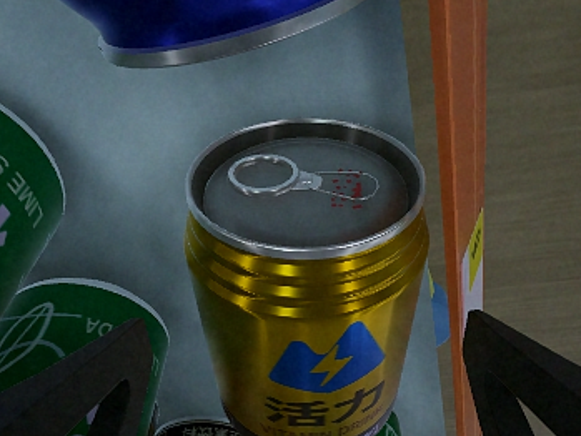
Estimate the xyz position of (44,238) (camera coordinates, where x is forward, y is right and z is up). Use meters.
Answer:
(0.137, -0.072, -0.006)

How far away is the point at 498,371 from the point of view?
9.2 cm

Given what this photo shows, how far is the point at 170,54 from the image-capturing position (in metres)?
0.069

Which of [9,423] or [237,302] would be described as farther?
[237,302]

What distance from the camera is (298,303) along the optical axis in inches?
3.81

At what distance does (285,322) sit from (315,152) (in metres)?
0.051

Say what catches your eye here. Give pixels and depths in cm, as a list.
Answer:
- gold can [298, 373]: 11.0 cm

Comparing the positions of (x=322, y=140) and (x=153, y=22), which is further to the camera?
(x=322, y=140)

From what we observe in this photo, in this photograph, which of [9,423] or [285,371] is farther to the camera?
[285,371]

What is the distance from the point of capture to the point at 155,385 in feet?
0.569

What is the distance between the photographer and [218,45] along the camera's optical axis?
0.067m

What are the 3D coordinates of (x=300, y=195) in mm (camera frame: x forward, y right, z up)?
(111, 3, 5)

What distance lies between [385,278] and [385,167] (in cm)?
3.5

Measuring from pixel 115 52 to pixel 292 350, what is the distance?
71 millimetres

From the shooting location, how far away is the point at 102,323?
0.162 metres

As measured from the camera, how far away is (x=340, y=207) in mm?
107

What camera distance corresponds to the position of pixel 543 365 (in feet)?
0.251

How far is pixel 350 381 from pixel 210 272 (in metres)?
0.046
